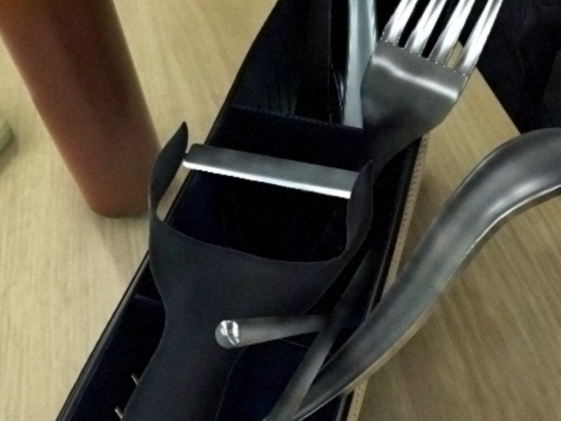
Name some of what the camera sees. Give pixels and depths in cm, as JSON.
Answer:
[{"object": "brown sauce bottle", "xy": [69, 31], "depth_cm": 23.2}, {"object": "fork", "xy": [394, 80], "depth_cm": 17.8}, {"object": "metal rod", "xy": [274, 329], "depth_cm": 11.1}, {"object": "black utensil", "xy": [186, 396], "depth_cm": 13.0}]

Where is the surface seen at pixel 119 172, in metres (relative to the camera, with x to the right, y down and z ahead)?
(-0.076, -0.018, 0.293)

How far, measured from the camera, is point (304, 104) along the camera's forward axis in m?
0.26

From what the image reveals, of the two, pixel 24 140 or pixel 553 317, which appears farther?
pixel 24 140

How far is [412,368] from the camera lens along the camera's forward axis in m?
0.26

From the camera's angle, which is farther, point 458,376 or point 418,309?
point 458,376

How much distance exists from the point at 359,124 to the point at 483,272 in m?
0.09

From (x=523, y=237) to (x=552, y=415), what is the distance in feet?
0.26

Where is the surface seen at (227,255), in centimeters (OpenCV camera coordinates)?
(-1.3, 1.1, 15.2)

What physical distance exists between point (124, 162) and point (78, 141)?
0.083 ft

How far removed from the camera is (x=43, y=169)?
34.8 cm

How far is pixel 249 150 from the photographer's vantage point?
0.21m

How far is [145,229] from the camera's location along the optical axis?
316 millimetres

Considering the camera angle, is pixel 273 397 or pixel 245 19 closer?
pixel 273 397

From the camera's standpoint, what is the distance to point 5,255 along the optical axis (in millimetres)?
313

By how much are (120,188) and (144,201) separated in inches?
0.69

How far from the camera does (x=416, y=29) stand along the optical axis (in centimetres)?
17.4

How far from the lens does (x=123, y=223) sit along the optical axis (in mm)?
319
